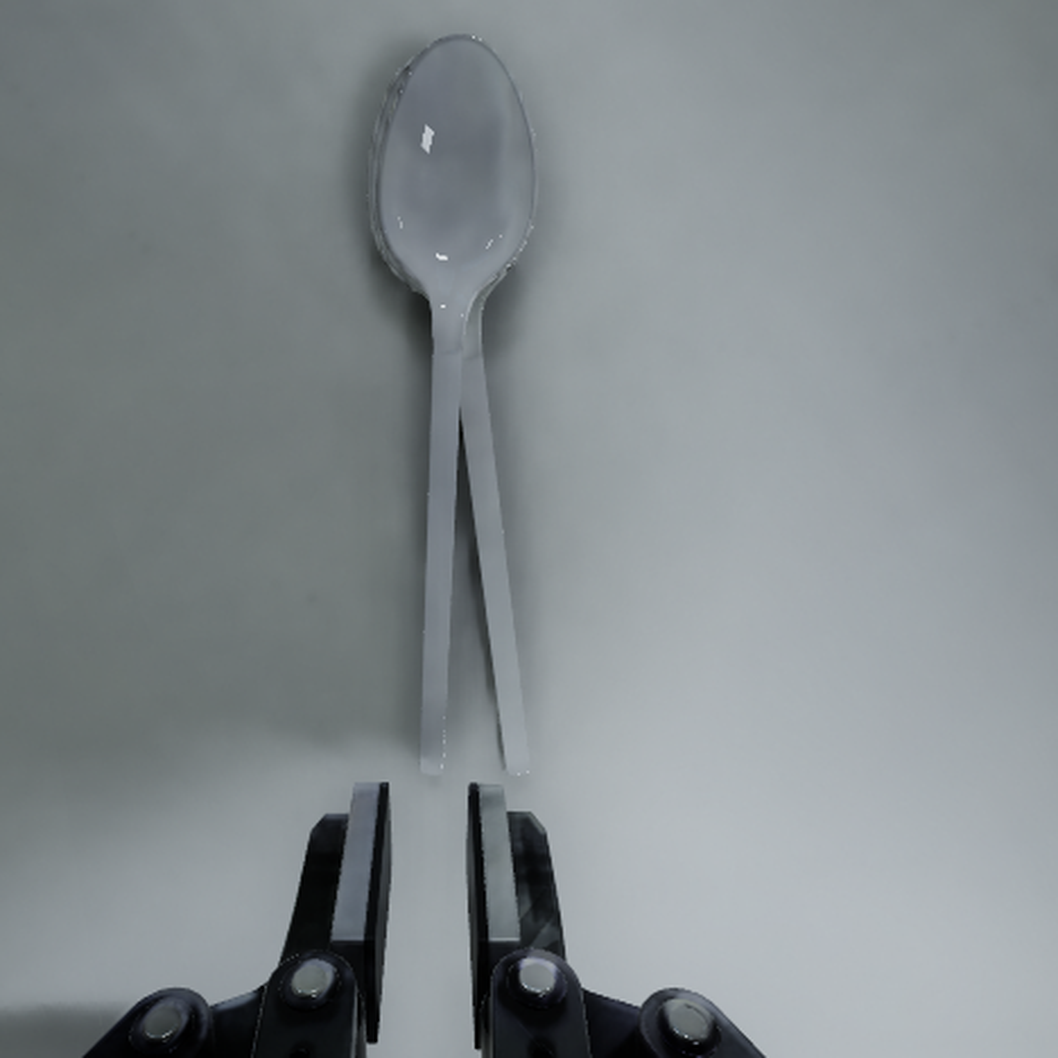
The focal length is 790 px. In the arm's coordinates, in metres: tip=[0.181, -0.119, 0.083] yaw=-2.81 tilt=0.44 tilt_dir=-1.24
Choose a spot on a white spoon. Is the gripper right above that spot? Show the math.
White spoon: pixel (448, 120)
Spot straight below the gripper: (428, 778)
Gap right in the image ≈ 0.005 m
Gap up in the image ≈ 0.150 m
Image right, in the arm's axes = (cos(yaw), sin(yaw)) = (cos(-2.81), sin(-2.81)) = (-0.946, -0.326)
Image up, in the arm's axes = (-sin(yaw), cos(yaw)) = (0.326, -0.946)
Move = gap right · image right + gap up · image up = 0.005 · (-0.946, -0.326) + 0.150 · (0.326, -0.946) = (0.044, -0.144) m
Goal = tip + move = (0.181, -0.119) + (0.044, -0.144) = (0.225, -0.263) m
Distance to move = √(0.044² + (-0.144)²) = 0.151 m
Lined up (within 0.02 m)? 0.151 ≥ 0.02, so no
